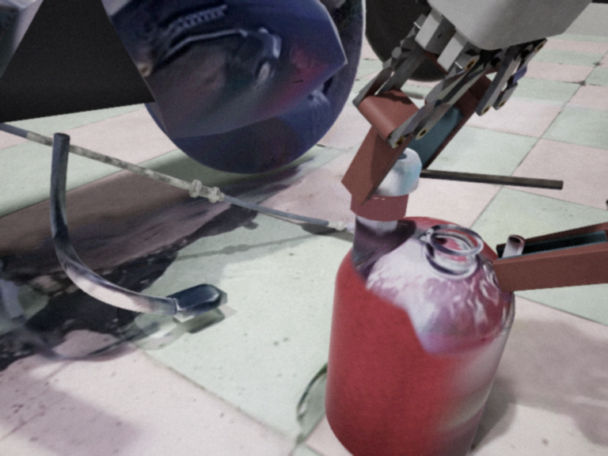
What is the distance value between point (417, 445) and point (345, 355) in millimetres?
79

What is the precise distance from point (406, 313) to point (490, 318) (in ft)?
0.171

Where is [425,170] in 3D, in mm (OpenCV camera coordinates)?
(76, -36, 303)

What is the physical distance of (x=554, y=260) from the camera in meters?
0.275

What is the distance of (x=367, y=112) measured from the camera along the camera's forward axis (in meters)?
0.236

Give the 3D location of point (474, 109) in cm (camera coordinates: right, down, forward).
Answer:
(9.9, -6.8, 28.1)

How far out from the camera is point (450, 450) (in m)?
0.347

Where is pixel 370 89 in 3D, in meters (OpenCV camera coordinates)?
(0.032, -0.067, 0.236)

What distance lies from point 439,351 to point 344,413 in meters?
0.105

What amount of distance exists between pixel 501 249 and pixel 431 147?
0.256 feet

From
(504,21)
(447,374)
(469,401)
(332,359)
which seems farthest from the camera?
(332,359)

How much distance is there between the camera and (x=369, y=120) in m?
0.238

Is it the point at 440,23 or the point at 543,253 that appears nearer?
the point at 440,23

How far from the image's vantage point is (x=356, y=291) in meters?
0.315

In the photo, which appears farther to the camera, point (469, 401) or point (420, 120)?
point (469, 401)

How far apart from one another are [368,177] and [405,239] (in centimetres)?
5.6

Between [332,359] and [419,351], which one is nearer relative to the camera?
[419,351]

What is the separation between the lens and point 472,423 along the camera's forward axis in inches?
13.55

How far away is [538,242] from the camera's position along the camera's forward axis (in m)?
0.295

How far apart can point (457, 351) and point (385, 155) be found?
0.126 metres

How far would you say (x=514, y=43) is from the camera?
0.689 ft

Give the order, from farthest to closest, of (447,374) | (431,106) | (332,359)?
(332,359), (447,374), (431,106)

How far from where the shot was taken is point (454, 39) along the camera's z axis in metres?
0.206
